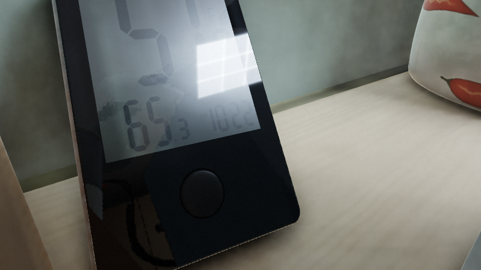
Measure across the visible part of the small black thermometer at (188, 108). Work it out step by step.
Actual size ≈ 5.8 cm
Endpoints: (70, 126), (267, 96)
Apparent size = √((267 - 70)² + (126 - 96)²) = 199 px
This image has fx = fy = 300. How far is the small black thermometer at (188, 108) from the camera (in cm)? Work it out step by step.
Distance = focal length × actual size / apparent size = 300 × 5.8 / 199 = 8.7 cm
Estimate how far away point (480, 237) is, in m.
0.067
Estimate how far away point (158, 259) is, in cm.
7.3
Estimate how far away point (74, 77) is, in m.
0.078
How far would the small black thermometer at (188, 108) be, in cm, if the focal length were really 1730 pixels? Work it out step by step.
Distance = focal length × actual size / apparent size = 1730 × 5.8 / 199 = 50.4 cm
